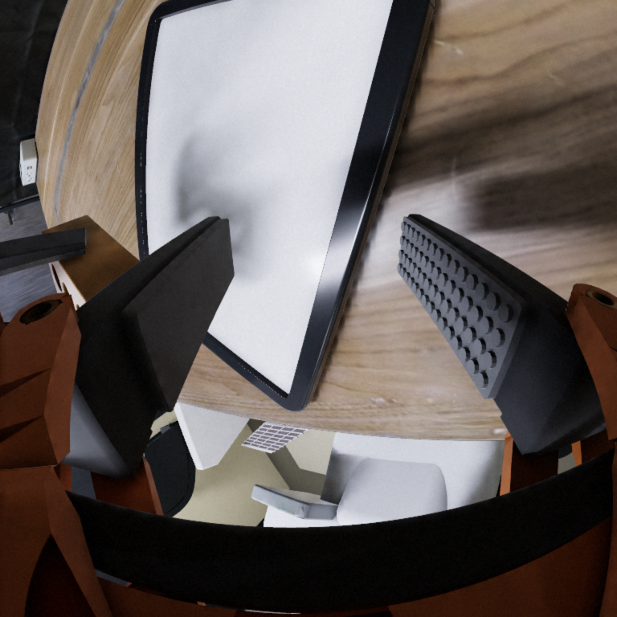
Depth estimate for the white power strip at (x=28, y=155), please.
approximately 48.3cm
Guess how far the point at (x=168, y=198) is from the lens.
approximately 21.4cm
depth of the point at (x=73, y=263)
approximately 12.7cm
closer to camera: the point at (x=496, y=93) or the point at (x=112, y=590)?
the point at (x=112, y=590)
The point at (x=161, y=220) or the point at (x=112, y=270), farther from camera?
the point at (x=161, y=220)
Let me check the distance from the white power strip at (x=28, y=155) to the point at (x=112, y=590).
approximately 95.3cm
